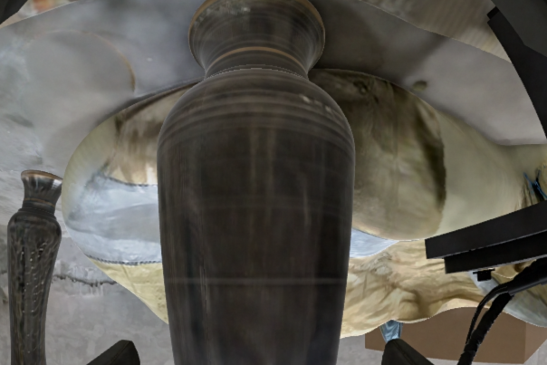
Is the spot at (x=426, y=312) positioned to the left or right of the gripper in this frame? Right.
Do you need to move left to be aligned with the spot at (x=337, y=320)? No.
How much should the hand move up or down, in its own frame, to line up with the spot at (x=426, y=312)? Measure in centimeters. Down by 20.5 centimeters.
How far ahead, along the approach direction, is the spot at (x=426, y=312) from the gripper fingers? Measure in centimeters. Around 20.6 centimeters.
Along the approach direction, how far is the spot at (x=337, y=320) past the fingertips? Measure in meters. Around 0.009 meters.
